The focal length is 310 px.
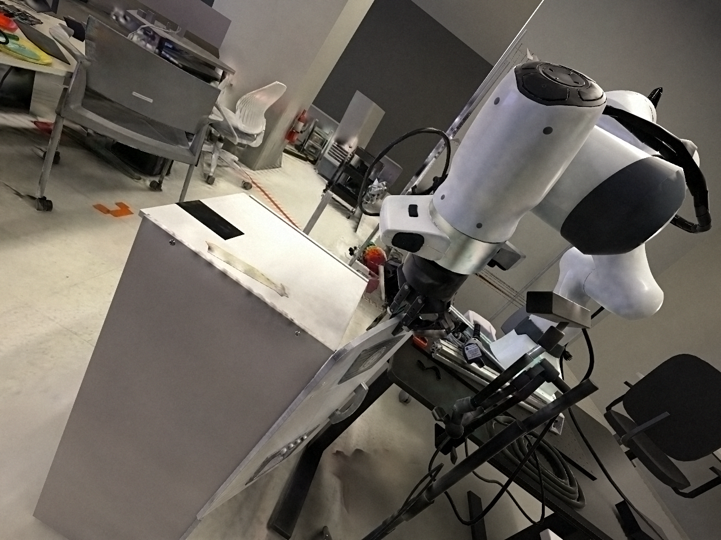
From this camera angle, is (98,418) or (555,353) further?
(555,353)

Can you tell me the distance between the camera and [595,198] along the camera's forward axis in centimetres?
27.2

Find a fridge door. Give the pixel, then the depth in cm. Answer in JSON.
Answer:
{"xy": [335, 374], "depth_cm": 43.1}

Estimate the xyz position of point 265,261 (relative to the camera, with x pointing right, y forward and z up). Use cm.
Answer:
(-14.1, 46.3, 1.2)

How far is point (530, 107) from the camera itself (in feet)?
0.717

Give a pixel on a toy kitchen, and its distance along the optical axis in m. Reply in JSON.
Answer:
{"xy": [262, 329], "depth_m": 0.401}

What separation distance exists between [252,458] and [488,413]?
430 millimetres

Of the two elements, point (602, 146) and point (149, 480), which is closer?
point (602, 146)

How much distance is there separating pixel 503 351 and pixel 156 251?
0.854 metres

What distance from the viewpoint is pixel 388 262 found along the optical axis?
1.427ft

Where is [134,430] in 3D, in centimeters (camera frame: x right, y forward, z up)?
(-37.8, 52.0, -26.9)

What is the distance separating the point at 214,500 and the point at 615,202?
0.700 metres

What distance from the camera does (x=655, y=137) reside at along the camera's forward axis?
12.83 inches

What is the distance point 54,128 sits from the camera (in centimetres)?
122.0

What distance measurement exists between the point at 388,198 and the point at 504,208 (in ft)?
0.403

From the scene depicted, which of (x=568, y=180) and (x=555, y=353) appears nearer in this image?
(x=568, y=180)

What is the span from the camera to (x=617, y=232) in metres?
0.270

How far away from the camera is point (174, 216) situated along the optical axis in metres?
0.418

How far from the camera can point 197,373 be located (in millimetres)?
449
